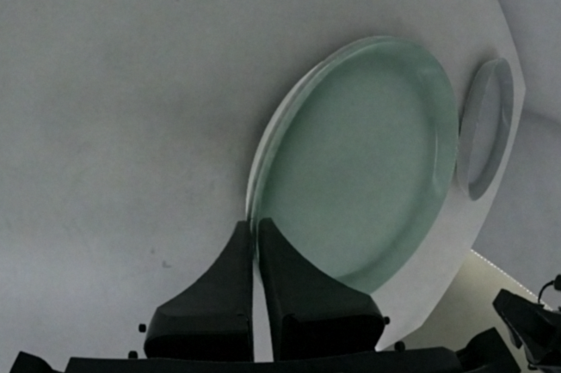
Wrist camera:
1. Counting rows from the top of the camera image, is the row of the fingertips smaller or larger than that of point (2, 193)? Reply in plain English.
The row number is larger for the fingertips.
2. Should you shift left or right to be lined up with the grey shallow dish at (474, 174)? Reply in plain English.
The grey shallow dish at (474, 174)? right.
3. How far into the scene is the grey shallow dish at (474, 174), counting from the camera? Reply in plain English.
It's roughly 0.268 m from the lens.
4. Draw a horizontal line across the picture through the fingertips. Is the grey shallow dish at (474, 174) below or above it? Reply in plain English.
The grey shallow dish at (474, 174) appears above the fingertips in the picture.
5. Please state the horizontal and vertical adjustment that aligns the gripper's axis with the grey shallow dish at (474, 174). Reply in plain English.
Move the gripper 0.304 m to the right and 0.023 m down.
